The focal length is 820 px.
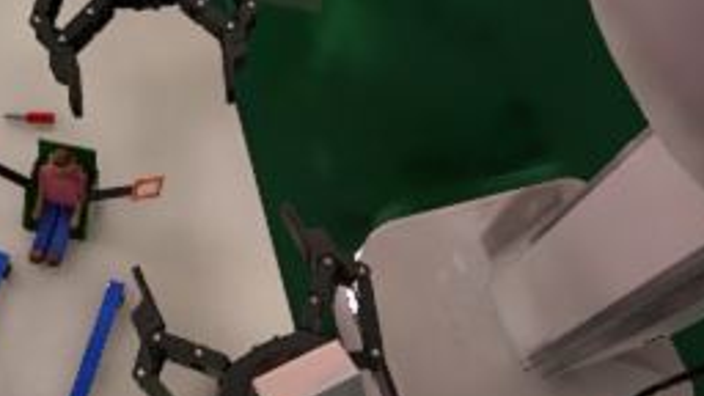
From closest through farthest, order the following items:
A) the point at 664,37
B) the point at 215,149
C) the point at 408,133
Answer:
1. the point at 664,37
2. the point at 215,149
3. the point at 408,133

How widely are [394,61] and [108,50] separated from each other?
111.2 centimetres

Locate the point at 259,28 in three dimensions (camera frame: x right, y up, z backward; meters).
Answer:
(-0.227, 0.416, -1.995)

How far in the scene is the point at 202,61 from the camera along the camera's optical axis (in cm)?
103.8

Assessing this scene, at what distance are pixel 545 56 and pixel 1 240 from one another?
5.236ft

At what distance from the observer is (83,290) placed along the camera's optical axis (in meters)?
0.88

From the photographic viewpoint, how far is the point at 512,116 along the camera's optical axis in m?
2.04

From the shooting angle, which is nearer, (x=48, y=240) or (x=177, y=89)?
(x=48, y=240)

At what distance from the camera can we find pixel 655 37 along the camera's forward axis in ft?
1.57

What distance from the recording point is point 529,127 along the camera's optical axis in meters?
2.04

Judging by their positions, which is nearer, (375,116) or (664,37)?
(664,37)

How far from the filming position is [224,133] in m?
1.00

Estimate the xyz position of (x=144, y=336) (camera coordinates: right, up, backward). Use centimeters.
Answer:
(-12.1, -8.1, -47.6)

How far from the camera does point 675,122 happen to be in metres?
0.53

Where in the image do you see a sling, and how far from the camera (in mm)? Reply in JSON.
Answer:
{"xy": [97, 196], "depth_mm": 868}

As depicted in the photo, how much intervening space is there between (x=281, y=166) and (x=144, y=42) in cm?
83.1

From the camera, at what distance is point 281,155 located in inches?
73.18

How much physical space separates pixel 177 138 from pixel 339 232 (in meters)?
0.86
